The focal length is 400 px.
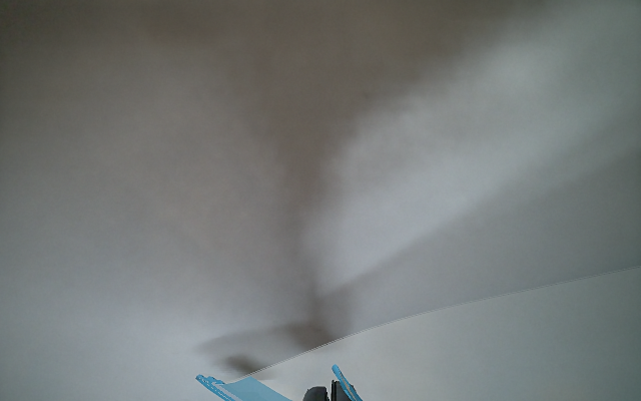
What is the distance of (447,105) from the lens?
0.046m

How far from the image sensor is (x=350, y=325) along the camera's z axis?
0.293 ft

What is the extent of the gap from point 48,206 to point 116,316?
0.037 meters

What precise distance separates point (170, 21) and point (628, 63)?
47mm

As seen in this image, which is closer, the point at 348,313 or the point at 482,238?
the point at 482,238

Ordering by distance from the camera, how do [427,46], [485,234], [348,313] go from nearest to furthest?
[427,46] < [485,234] < [348,313]

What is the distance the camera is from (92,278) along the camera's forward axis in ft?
0.251

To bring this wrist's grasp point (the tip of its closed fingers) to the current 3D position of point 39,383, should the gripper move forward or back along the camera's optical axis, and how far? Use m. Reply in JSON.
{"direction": "forward", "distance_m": 0.030}

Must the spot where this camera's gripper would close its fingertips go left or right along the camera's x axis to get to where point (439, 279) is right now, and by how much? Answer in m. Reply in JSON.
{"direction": "right", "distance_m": 0.020}

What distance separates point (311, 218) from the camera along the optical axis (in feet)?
0.203

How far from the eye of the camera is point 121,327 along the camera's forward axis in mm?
93

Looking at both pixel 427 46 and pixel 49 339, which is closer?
pixel 427 46

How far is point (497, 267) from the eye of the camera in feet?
0.232

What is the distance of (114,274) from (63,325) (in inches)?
1.21

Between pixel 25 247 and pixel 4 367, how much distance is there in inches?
2.82

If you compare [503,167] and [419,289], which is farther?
[419,289]

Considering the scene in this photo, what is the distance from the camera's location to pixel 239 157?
0.053 meters

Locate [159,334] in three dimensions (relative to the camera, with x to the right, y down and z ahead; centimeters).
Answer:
(-3.8, 3.2, 9.5)

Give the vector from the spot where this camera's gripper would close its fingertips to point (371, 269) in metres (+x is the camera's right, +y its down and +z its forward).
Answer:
(0.007, -0.035, -0.022)

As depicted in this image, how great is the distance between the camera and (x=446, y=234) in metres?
0.064

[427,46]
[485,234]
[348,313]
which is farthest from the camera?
[348,313]

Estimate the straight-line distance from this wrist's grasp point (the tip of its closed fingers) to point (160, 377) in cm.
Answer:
5.5

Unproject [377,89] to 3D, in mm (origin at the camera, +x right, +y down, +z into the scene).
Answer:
(6, -12, 45)

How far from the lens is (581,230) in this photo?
0.062 m

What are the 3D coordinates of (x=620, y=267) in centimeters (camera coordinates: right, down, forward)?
(5.2, 1.2, 7.0)

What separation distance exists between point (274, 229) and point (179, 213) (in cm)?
1.5

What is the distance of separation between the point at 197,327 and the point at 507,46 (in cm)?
8.3
